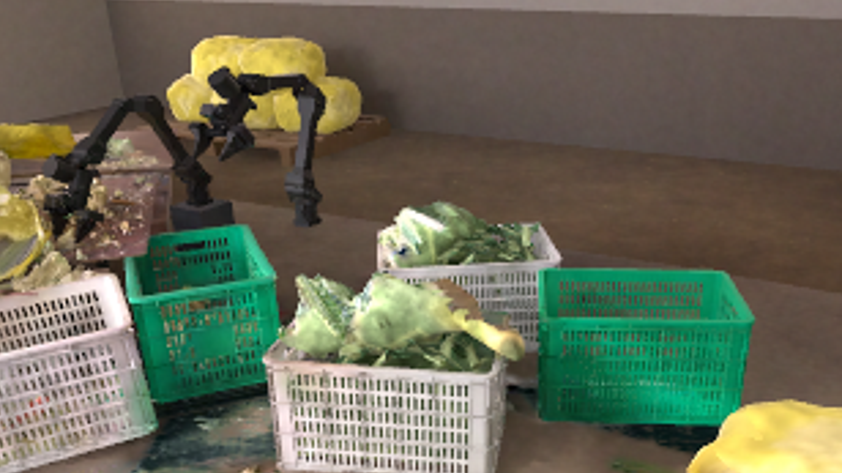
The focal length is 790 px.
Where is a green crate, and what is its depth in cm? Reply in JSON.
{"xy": [720, 326], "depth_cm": 193.5}
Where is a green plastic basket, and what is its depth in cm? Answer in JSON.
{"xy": [211, 345], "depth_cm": 206.5}
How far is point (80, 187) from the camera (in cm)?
221.7
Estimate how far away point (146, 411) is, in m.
1.92
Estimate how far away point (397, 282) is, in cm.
173.1
